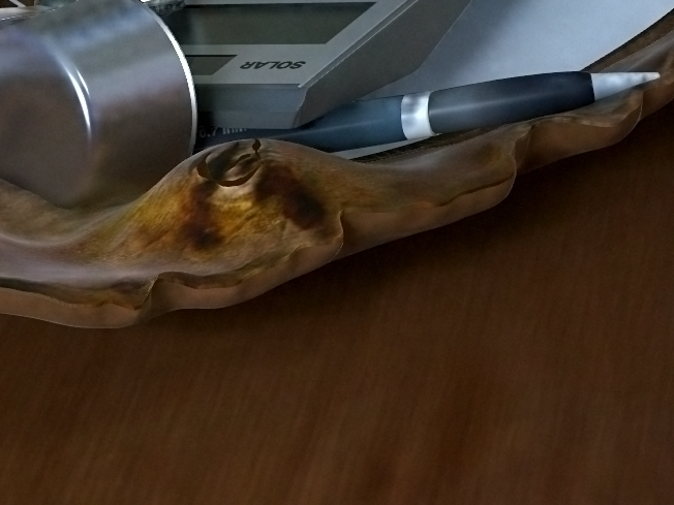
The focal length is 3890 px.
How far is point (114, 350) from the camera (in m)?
0.904
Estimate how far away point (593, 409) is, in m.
0.872
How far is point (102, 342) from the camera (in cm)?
90.8
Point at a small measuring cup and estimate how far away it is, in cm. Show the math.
Location: (78, 116)
Edge pixels: (43, 13), (118, 196)
Size in pixels = sqrt((118 - 43)^2 + (196 - 13)^2) = 198 px
Physical size ≈ 4.6 cm
Distance from the camera = focal length * physical size / size in pixels = 3890 * 4.6 / 198 = 90.4 cm
